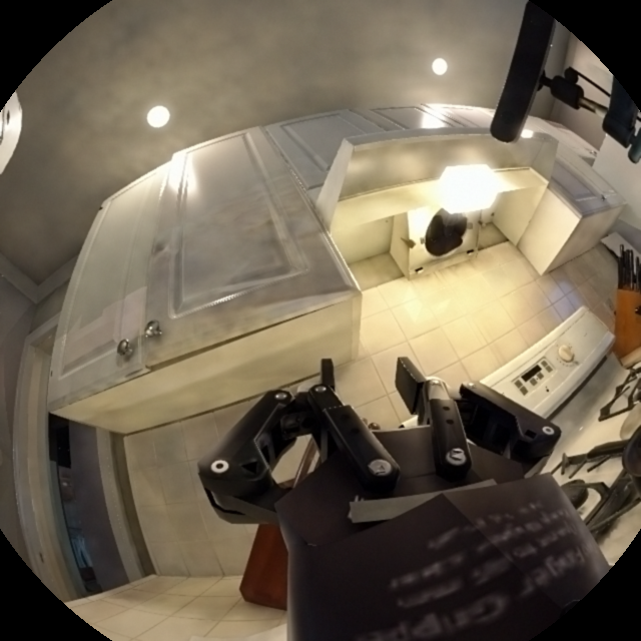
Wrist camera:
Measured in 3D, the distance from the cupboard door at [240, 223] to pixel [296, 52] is 95.9 cm.
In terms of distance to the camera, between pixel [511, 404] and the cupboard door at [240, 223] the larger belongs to the cupboard door at [240, 223].
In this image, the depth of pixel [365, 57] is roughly 77.2 cm.
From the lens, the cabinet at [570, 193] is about 52.1 cm away.
